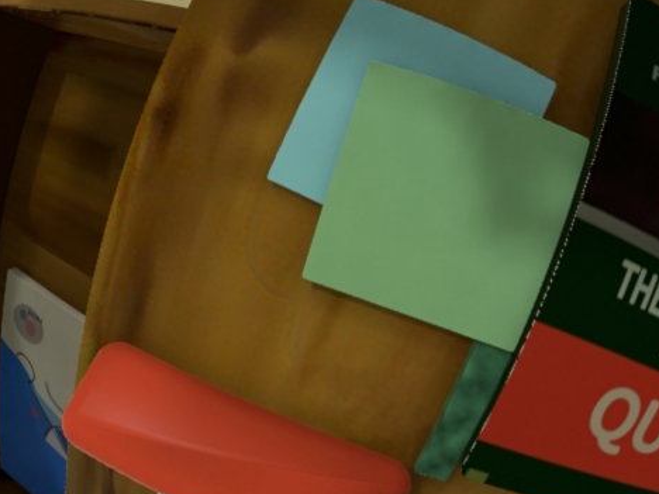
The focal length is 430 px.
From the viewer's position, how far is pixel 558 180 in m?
0.16

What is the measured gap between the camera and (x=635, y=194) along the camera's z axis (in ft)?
0.48

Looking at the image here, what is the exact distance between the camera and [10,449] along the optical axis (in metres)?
0.39

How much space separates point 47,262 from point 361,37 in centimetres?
35.8

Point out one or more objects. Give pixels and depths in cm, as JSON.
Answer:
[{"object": "red glasses case", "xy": [135, 429], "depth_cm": 16.6}, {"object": "dark green bar", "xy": [447, 438], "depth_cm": 17.8}]

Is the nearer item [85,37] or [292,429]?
[292,429]

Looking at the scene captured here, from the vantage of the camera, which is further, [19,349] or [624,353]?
[19,349]

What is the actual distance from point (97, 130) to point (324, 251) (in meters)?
0.28

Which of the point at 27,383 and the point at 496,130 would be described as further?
the point at 27,383

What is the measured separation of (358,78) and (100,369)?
6.99 inches

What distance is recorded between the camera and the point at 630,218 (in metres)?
0.15

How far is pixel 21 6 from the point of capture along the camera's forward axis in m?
0.24

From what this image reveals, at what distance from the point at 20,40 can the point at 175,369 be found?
0.35m

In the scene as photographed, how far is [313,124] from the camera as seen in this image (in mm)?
178

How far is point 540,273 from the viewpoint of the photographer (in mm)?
162

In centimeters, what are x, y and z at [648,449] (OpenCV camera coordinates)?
(15.6, 9.3, 15.2)

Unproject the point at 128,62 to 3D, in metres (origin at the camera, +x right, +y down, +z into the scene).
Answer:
(-0.170, -0.163, 0.323)

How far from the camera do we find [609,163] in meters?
0.15
